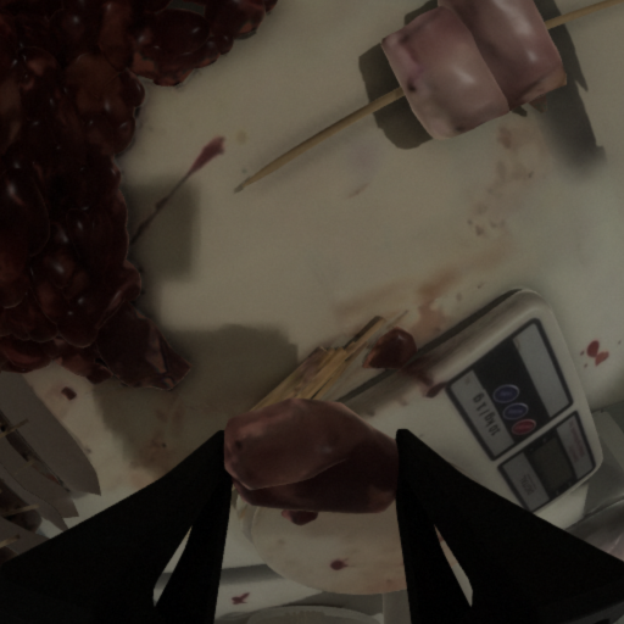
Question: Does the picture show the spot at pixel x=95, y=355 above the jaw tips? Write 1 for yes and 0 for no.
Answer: 1

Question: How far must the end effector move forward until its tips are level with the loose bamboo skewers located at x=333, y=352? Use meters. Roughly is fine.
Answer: 0.09 meters

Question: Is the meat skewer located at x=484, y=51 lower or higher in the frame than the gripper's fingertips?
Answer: higher

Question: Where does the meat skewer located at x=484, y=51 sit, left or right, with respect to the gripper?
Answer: right

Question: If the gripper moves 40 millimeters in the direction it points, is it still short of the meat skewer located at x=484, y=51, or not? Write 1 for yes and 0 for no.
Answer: 1

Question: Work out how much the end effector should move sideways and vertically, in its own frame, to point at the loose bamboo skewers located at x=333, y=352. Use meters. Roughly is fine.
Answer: right by 0.01 meters and down by 0.02 meters

